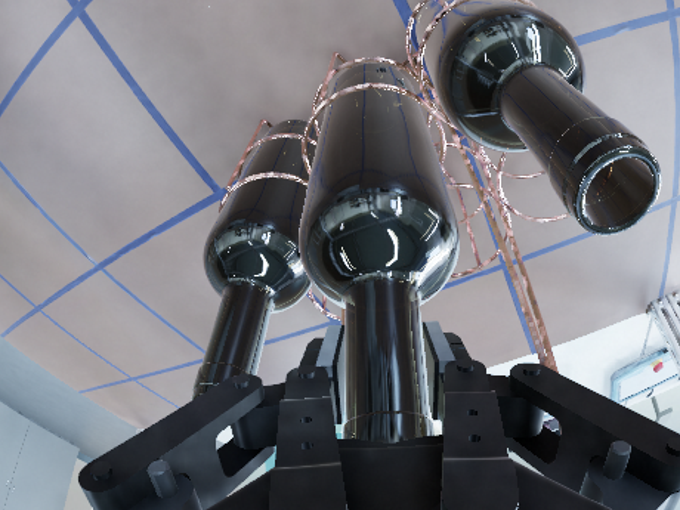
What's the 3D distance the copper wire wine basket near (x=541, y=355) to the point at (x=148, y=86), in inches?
The distance is about 14 inches.
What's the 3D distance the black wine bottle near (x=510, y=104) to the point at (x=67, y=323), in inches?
The distance is about 29 inches.
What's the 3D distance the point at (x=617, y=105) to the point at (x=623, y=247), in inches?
The distance is about 8 inches.
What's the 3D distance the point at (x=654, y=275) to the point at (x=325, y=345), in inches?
The distance is about 23 inches.
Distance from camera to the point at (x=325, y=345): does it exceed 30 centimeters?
No.
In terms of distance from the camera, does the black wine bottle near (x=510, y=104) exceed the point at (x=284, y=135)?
No.
